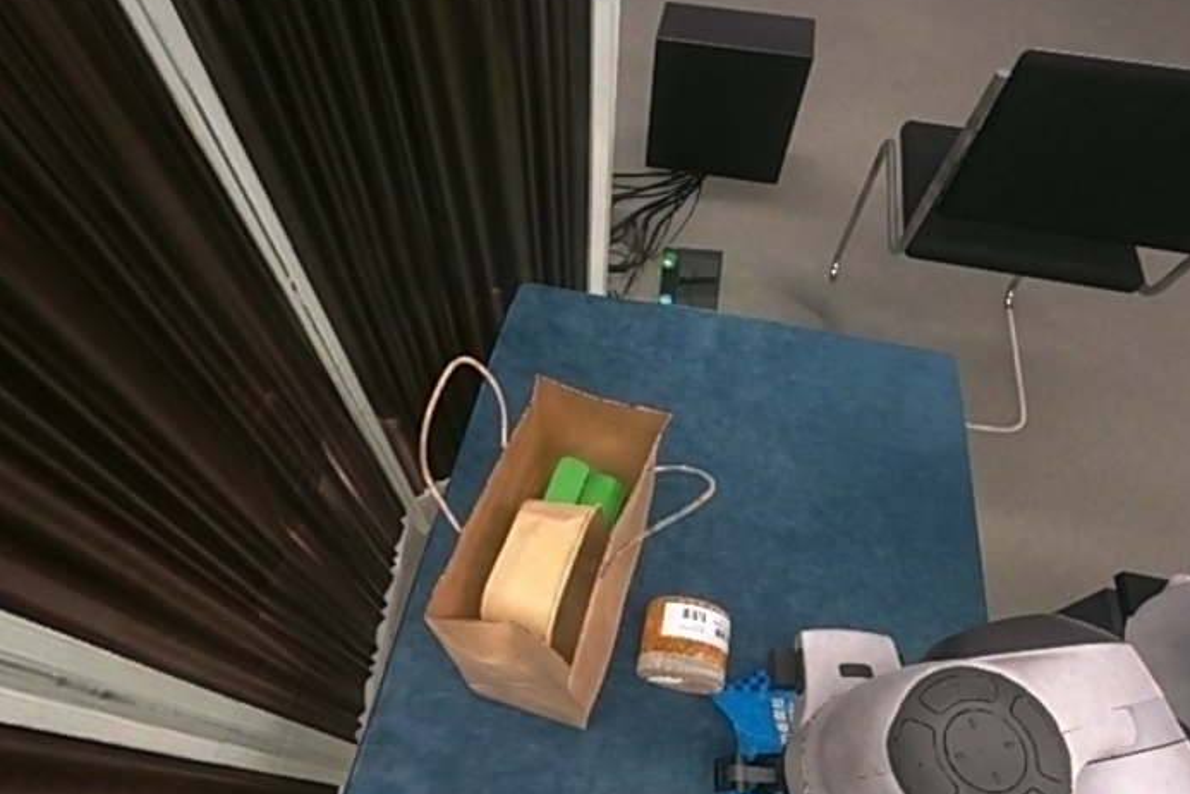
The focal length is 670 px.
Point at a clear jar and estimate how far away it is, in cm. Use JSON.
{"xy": [706, 641], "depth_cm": 60.9}
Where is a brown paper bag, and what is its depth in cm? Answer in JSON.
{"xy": [522, 681], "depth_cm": 53.4}
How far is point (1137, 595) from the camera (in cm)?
70.3
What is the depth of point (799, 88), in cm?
186.3
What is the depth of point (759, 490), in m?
0.776
